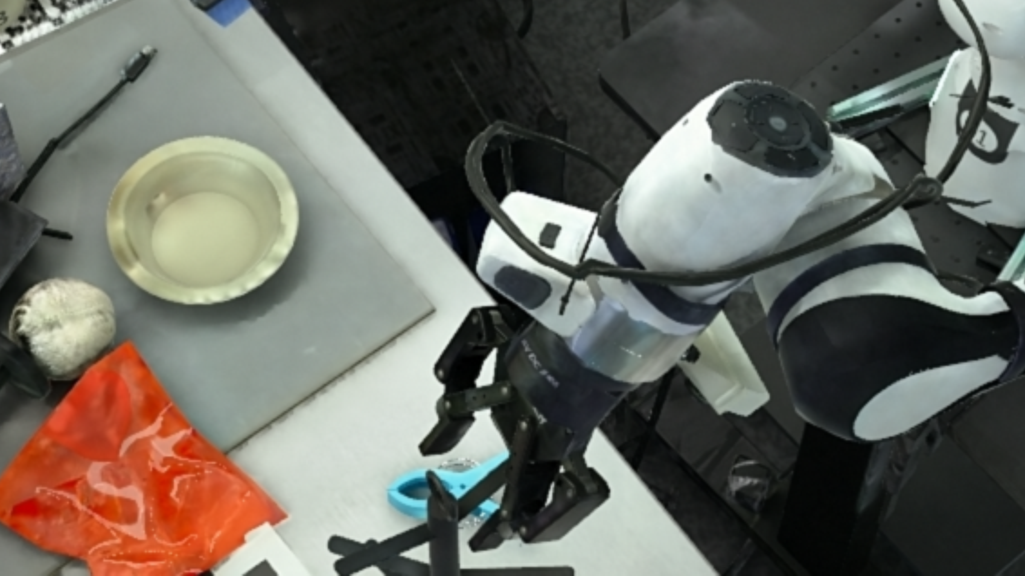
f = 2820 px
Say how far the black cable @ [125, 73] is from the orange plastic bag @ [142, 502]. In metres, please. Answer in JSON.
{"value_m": 0.40}

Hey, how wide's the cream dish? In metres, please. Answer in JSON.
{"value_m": 0.16}

